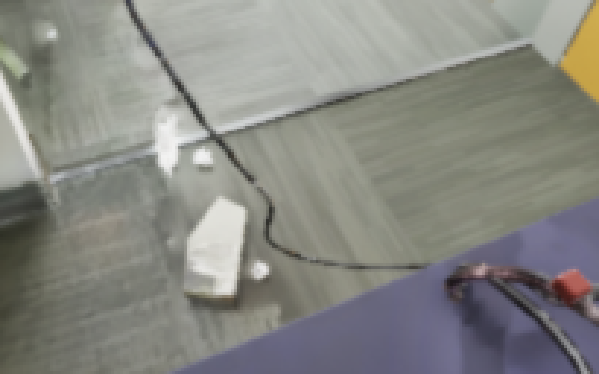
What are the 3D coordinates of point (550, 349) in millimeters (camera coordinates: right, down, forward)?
(121, 79, 314)

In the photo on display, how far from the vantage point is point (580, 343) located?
12.50 inches

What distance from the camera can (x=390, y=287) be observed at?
1.062ft

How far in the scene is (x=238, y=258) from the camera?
113.8cm

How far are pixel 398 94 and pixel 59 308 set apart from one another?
0.911m

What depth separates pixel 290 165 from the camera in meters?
1.317

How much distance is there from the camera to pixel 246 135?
135.5 cm

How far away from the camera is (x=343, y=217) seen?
4.104 ft

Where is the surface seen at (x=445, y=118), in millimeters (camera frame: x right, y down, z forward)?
(333, -167, 1438)

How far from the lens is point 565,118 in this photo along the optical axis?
4.820ft

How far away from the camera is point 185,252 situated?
1168 millimetres

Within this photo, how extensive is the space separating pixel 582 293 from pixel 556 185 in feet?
3.856

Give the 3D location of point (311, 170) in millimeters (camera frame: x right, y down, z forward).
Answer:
(16, -39, 1313)

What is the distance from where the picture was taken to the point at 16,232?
115.6 centimetres
